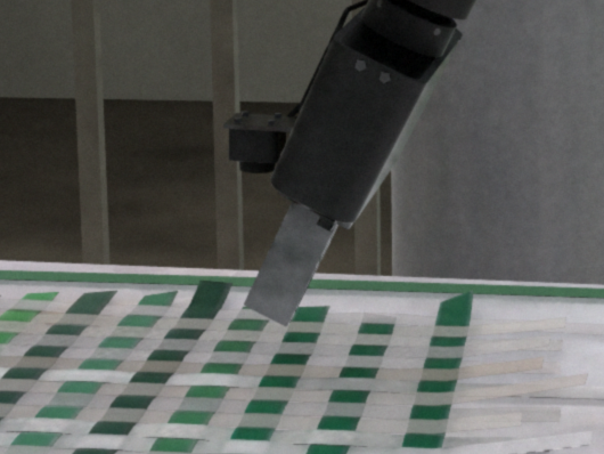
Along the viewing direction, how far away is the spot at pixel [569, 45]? Around 1.44 meters
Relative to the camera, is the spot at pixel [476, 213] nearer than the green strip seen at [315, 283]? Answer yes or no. No
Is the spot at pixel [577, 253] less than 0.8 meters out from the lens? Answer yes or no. No
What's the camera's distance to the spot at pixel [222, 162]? Around 1.95 meters
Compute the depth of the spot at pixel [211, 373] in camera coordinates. Around 1.06 meters
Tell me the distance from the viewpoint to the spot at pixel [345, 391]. Around 1.03 meters
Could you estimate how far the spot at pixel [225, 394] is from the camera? Around 1.03 meters
